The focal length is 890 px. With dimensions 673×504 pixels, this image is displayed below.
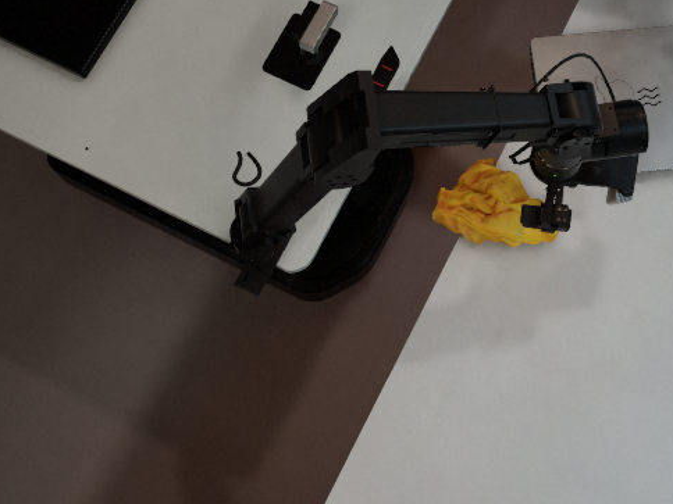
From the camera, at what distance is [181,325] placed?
2.026 m

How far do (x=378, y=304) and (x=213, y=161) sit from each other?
789 millimetres

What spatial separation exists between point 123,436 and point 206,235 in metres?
0.479

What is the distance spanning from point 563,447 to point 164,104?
0.763 meters

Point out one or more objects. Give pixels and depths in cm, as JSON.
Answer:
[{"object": "yellow rag", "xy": [498, 199], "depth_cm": 122.6}]

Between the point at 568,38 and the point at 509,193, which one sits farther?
the point at 568,38

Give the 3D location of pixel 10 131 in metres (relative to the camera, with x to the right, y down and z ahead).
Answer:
(-0.494, -0.183, 1.355)

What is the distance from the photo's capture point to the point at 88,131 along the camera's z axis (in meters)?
1.350

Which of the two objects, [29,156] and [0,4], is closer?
[0,4]

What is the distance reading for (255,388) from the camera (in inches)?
77.98

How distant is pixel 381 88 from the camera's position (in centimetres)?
134.7

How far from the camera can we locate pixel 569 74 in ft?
4.310

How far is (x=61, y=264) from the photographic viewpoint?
81.74 inches

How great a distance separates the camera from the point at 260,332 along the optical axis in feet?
6.608

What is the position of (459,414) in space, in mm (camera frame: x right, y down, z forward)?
(167, 220, 1209)

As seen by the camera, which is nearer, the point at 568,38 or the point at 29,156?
the point at 568,38

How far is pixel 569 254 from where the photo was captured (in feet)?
4.145

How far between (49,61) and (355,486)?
2.579ft
